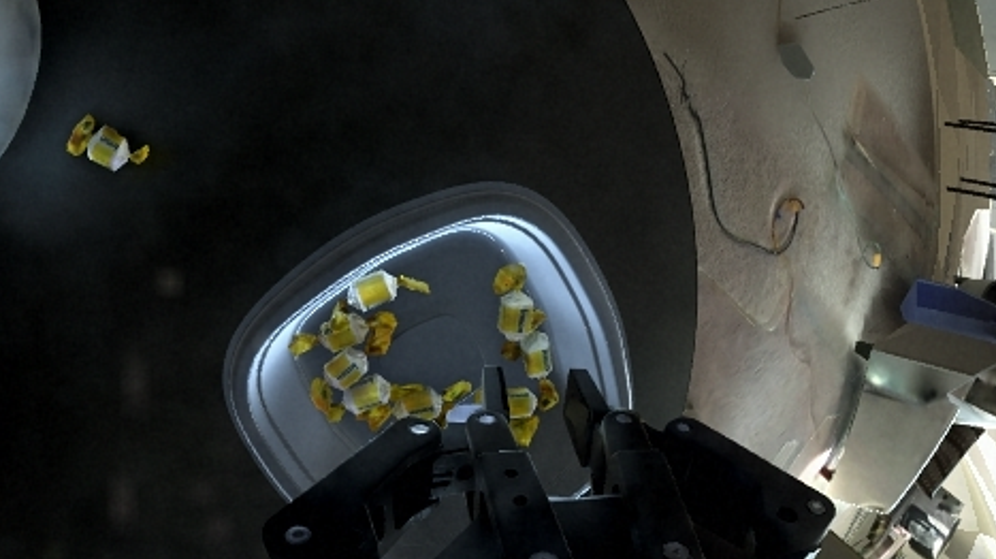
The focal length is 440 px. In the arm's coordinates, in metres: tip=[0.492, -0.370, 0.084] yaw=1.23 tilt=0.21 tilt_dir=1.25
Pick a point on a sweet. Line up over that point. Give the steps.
Sweet: at (515, 304)
Spot straight below the gripper: (484, 327)
Gap right in the image ≈ 0.012 m
Gap up in the image ≈ 0.017 m
Image right, in the arm's axes = (cos(yaw), sin(yaw)) = (cos(1.23), sin(1.23)) = (0.334, 0.942)
Image up, in the arm's axes = (-sin(yaw), cos(yaw)) = (-0.942, 0.334)
Move = gap right * image right + gap up * image up = 0.012 * (0.334, 0.942) + 0.017 * (-0.942, 0.334) = (-0.012, 0.017) m
New position = tip + move = (0.492, -0.370) + (-0.012, 0.017) = (0.480, -0.353) m
Length of the move = sqrt((-0.012)^2 + 0.017^2) = 0.021 m
Lined up before moving (within 0.02 m)? 0.021 >= 0.02, so no
